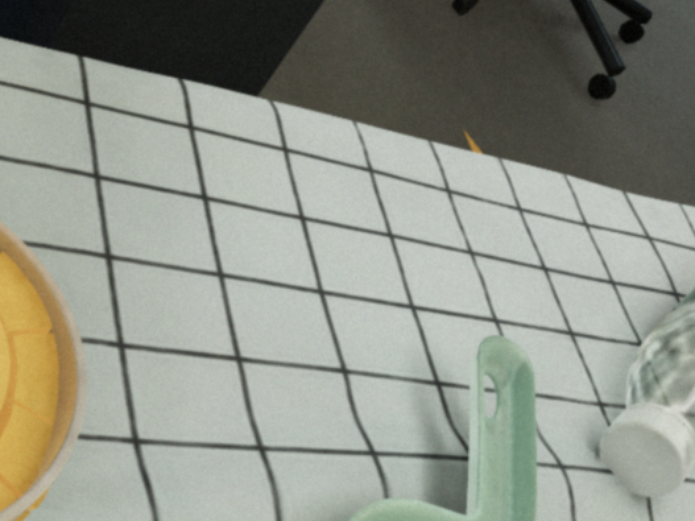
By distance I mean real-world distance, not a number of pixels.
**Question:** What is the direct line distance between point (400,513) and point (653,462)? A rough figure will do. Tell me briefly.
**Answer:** Just about 0.15m.

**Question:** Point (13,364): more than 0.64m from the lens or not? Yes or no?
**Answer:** no

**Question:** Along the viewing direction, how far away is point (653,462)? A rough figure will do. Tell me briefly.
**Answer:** Depth: 0.47m.

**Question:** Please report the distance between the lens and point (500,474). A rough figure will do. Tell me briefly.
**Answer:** I'd estimate 0.41m.

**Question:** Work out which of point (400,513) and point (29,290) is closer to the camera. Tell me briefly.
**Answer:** Point (29,290), by the look of it.

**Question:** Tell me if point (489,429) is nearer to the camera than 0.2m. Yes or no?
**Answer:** no

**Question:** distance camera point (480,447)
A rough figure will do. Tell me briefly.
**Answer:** That's 0.39m.

